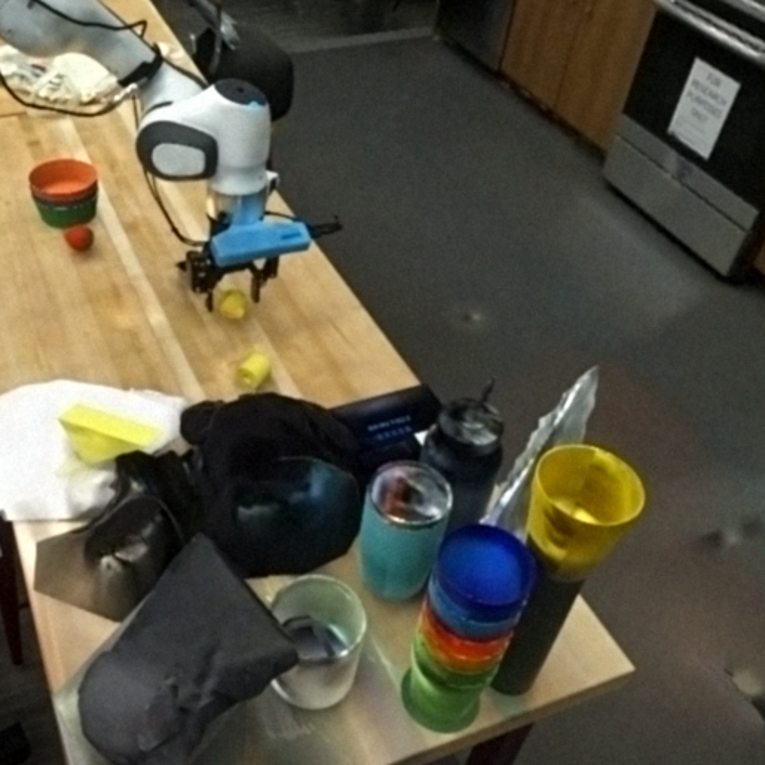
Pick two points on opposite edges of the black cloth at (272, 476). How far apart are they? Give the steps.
Physical size ≈ 23.0 cm
Edges: (265, 392), (282, 576)
Size in the image = √((282 − 265)² + (576 − 392)²) = 185 px
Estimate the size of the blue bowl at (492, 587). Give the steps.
Physical size ≈ 8.3 cm
Edges: (438, 550), (527, 595)
Size in the image = √((527 − 438)² + (595 − 550)²) = 100 px
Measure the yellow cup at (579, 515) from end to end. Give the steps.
Physical size ≈ 12.0 cm
Edges: (558, 580), (602, 450)
Size in the image = √((602 − 558)² + (580 − 450)²) = 137 px
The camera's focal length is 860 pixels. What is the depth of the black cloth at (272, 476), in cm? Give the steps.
Depth = focal length × physical size / size in the image = 860 × 23.0 / 185 = 106.9 cm
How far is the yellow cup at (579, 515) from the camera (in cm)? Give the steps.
Depth = focal length × physical size / size in the image = 860 × 12.0 / 137 = 75.3 cm
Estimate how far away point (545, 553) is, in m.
0.735
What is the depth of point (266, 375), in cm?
122.7
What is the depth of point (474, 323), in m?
2.924
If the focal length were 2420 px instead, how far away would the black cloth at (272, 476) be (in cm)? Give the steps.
Depth = focal length × physical size / size in the image = 2420 × 23.0 / 185 = 300.9 cm
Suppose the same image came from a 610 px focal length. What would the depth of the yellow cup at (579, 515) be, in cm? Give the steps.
Depth = focal length × physical size / size in the image = 610 × 12.0 / 137 = 53.4 cm
